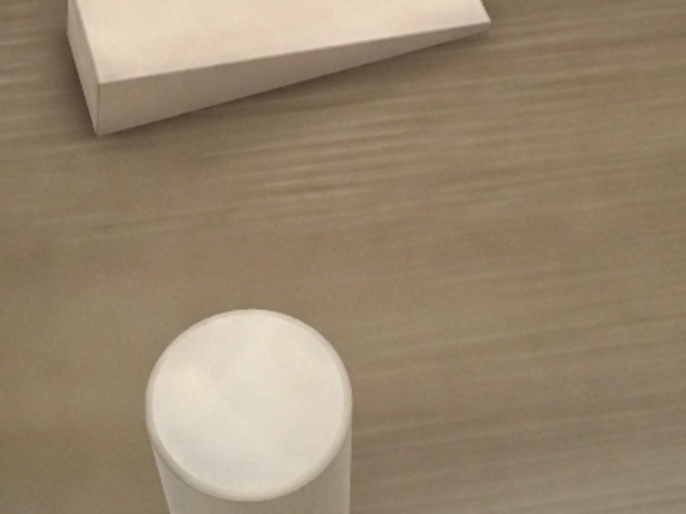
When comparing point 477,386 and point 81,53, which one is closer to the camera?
point 477,386

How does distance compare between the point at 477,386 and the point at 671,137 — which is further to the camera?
the point at 671,137

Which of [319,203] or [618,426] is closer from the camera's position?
[618,426]

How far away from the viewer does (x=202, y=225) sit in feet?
1.112

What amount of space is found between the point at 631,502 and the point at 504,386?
34 millimetres

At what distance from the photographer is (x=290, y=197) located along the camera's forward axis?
342 mm

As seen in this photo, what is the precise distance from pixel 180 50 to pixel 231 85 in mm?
15

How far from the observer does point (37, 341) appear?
32.7cm

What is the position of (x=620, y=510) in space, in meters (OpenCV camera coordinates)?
(0.054, 0.049, 0.310)

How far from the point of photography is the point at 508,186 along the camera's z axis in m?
0.343

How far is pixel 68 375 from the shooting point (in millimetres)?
323

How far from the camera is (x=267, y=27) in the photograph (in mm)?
347

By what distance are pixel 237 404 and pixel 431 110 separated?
0.471ft

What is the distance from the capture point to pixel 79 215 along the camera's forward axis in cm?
34.0

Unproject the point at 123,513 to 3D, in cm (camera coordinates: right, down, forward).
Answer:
(-4.3, 5.0, 31.0)

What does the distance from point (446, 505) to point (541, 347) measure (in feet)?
0.129

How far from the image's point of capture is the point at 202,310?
0.330 metres
